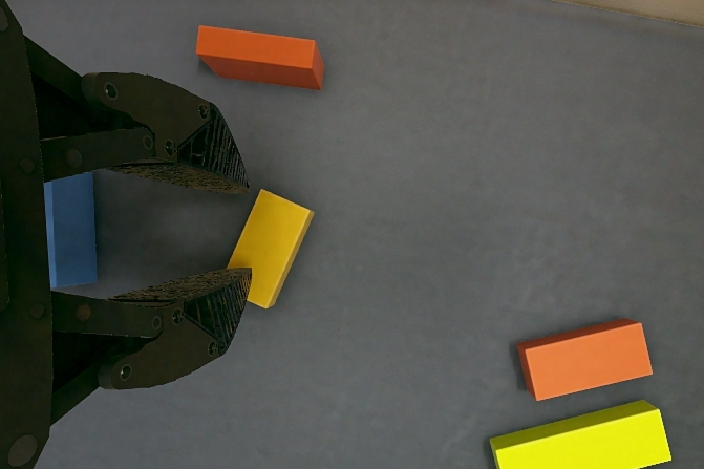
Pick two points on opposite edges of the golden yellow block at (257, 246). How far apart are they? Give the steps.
Real size ≈ 3.0 cm
Edge pixels: (239, 238), (292, 261)
Size in pixels = √((292 − 239)² + (261 − 238)²) = 58 px
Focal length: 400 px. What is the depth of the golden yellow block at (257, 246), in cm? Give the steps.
Depth = focal length × real size ÷ size in pixels = 400 × 3.0 ÷ 58 = 20.7 cm
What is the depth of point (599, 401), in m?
0.226
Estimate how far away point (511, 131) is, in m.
0.223
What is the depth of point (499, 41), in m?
0.222
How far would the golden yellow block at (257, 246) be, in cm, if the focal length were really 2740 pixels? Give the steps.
Depth = focal length × real size ÷ size in pixels = 2740 × 3.0 ÷ 58 = 141.7 cm
